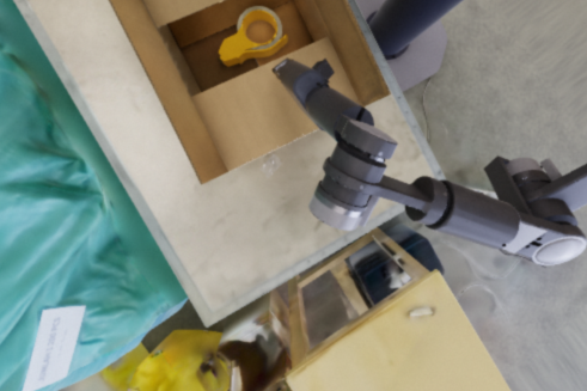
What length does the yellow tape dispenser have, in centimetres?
14.9
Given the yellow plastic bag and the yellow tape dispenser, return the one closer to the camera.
yellow tape dispenser
